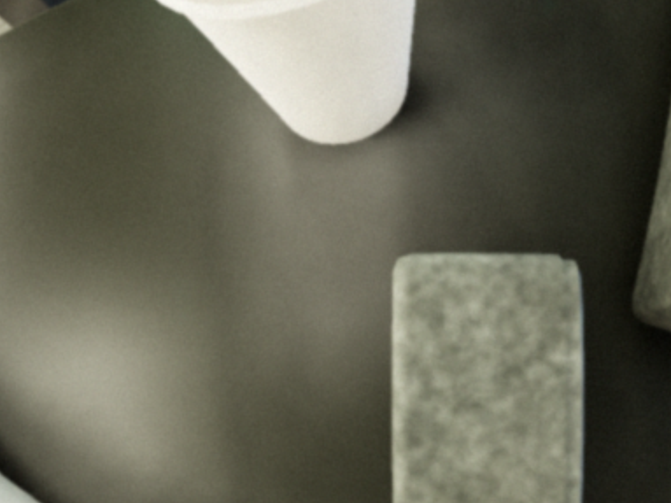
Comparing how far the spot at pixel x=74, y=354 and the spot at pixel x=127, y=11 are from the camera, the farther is the spot at pixel x=127, y=11.
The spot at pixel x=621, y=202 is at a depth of 5.2 inches.
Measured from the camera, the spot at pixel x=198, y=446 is 5.5 inches away.
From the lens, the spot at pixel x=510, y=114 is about 5.7 inches away.
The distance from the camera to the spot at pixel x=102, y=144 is 6.6 inches.
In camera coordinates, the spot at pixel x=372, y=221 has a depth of 5.7 inches.
